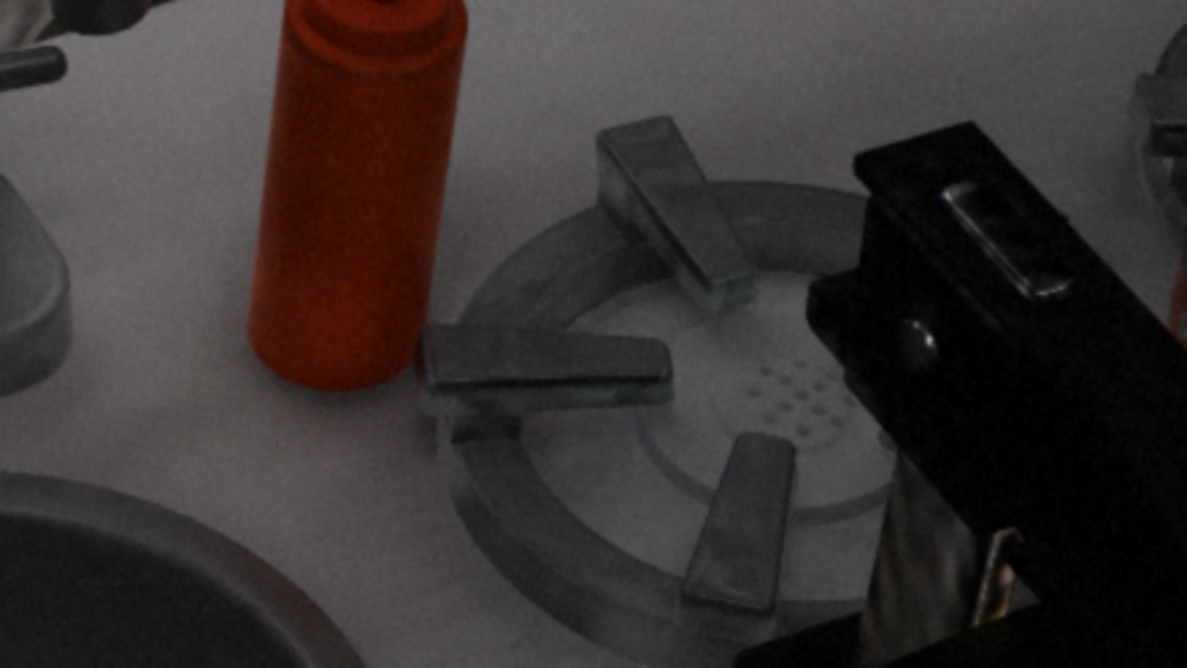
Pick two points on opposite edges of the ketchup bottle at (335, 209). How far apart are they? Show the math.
True size ≈ 3.5 cm
Edge pixels: (262, 199), (440, 224)
Apparent size = √((440 - 262)² + (224 - 199)²) = 180 px
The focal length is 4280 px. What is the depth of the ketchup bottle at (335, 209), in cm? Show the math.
Distance from the camera = focal length · true size / apparent size = 4280 · 3.5 / 180 = 83.2 cm
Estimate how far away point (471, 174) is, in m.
0.901
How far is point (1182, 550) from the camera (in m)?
0.405
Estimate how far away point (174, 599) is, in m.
0.813
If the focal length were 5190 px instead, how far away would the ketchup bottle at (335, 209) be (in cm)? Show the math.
Distance from the camera = focal length · true size / apparent size = 5190 · 3.5 / 180 = 100.9 cm
